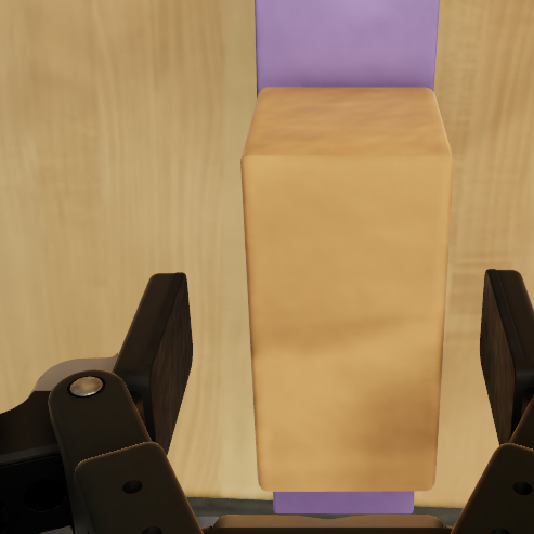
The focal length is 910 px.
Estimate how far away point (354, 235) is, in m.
0.16
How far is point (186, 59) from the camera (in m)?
0.38
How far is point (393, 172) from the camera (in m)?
0.16
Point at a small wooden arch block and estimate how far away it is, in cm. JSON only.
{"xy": [366, 386], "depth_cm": 17.6}
